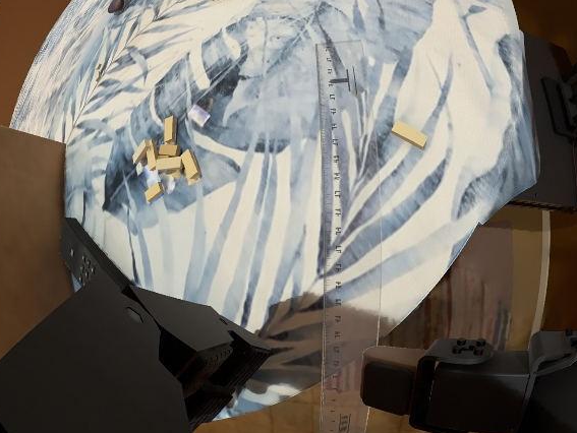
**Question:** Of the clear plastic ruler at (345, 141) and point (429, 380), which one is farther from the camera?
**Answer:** the clear plastic ruler at (345, 141)

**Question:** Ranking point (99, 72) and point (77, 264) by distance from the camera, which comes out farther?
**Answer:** point (99, 72)

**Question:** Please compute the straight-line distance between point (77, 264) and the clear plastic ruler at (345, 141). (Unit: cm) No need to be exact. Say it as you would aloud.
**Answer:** twenty-four centimetres

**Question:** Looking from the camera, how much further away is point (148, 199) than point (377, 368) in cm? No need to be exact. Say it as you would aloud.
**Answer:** eight centimetres

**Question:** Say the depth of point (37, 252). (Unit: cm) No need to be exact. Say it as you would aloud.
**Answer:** sixteen centimetres

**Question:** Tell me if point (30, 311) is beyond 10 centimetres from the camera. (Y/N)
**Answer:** Y

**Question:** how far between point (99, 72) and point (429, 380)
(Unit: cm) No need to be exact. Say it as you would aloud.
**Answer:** thirty-nine centimetres

